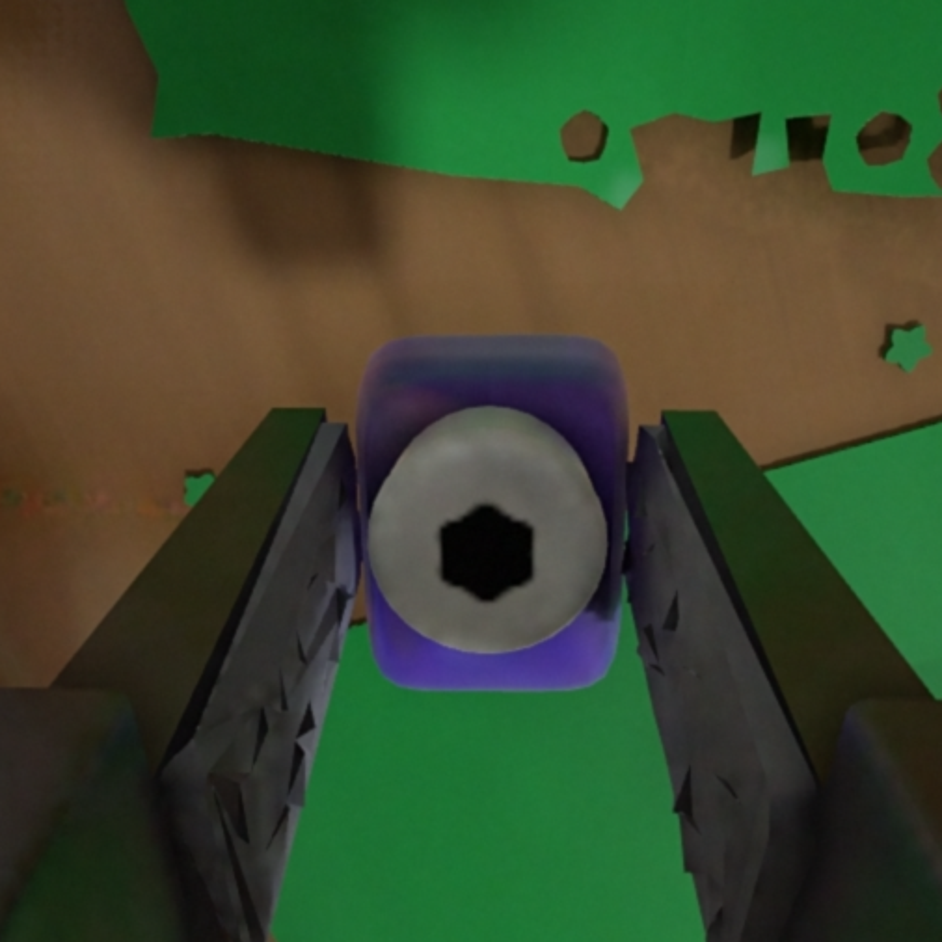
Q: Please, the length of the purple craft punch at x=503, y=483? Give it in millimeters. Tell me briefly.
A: The maximum extent of the purple craft punch at x=503, y=483 is roughly 30 mm.
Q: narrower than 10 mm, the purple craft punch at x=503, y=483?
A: no
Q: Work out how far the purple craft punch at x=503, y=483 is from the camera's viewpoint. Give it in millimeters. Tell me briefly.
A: Looking through the camera, the purple craft punch at x=503, y=483 is about 52 mm away.
